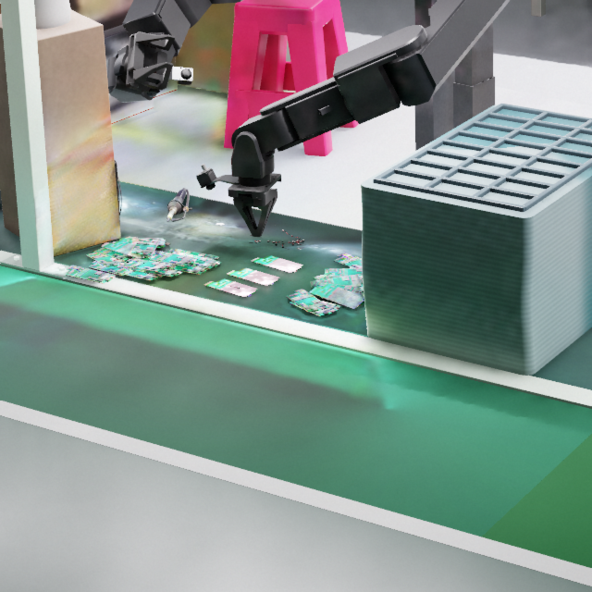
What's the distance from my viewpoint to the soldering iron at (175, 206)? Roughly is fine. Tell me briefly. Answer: Around 3.8 m.
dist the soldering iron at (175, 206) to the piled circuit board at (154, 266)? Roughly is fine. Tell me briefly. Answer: I'd say 0.3 m.
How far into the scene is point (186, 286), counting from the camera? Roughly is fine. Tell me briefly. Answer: The camera is 3.5 m from point (186, 286).
